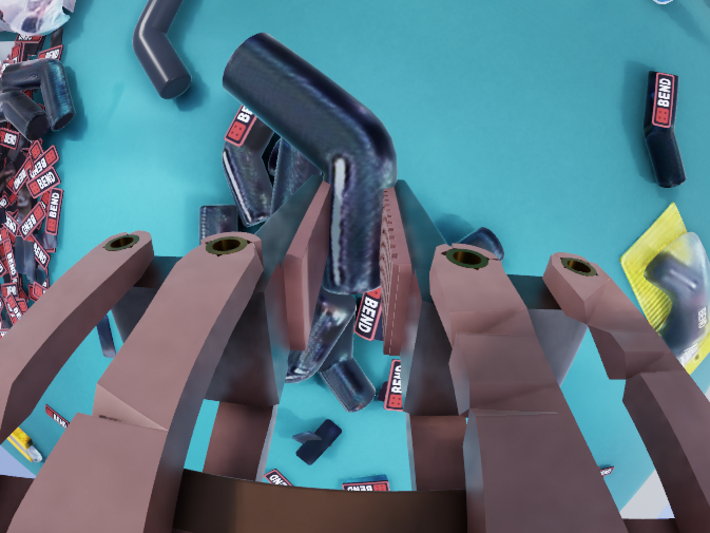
> Ranking the surface at (471, 468) and the surface at (152, 163) by distance from the camera, which comes out farther?
The surface at (152, 163).
> How far from the yellow blister pack at (689, 290) is the surface at (690, 186)?
~7.8 cm.
> I need to know which is nearer the camera, the surface at (263, 488) or the yellow blister pack at (689, 290).
The surface at (263, 488).
> Compute the depth of the red label at (56, 202) in camera coordinates.
~20.4 cm.
> Tell me which of the surface at (638, 467) and the surface at (645, 160) sits nearer to the lens.
The surface at (645, 160).
> Can you measure the surface at (263, 488) to the red label at (56, 202)?
~29.1 cm.
> If I'm looking through this camera, how far away is the surface at (252, 184)?
~17.8 cm.
> What's the depth to the surface at (690, 186)?
~18.0 cm.
